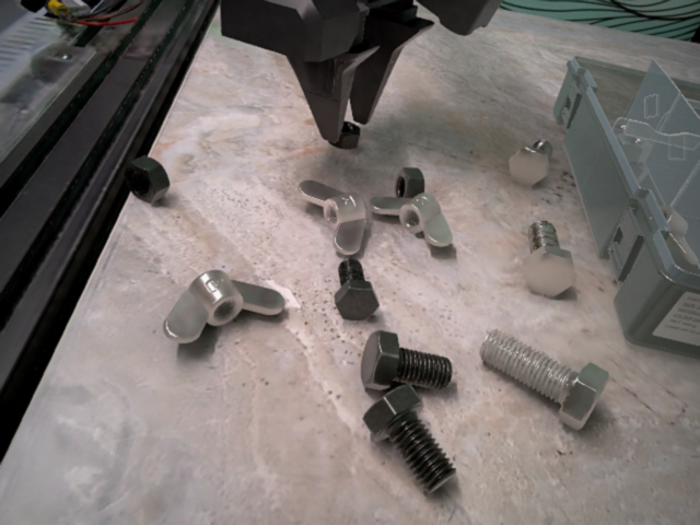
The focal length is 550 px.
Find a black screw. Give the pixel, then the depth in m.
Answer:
(423,452), 0.189 m

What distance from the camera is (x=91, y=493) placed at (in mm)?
174

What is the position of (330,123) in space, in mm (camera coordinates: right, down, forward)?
(-12, -88, 350)

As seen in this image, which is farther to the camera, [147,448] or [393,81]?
[393,81]

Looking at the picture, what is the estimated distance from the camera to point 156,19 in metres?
0.507

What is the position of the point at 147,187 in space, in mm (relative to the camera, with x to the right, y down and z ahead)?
(-109, -40, 298)

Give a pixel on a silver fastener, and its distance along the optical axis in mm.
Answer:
[217,299], 225 mm

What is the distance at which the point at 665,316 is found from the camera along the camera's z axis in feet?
0.822

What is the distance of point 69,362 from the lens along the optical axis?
210mm

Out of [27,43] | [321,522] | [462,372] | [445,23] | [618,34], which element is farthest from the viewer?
[618,34]

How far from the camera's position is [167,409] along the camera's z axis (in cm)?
20.2

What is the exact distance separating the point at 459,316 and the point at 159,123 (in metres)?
0.265

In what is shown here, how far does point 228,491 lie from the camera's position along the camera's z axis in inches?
7.18

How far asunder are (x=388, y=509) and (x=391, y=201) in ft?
0.577

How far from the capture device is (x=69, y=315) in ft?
0.830

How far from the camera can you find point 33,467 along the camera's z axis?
0.178 meters

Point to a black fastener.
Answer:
(137,176)

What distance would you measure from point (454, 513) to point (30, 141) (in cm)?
29.8

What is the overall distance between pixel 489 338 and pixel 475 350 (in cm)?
1.6

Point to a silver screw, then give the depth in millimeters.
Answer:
[595,378], 216 millimeters

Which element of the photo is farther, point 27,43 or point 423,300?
point 27,43
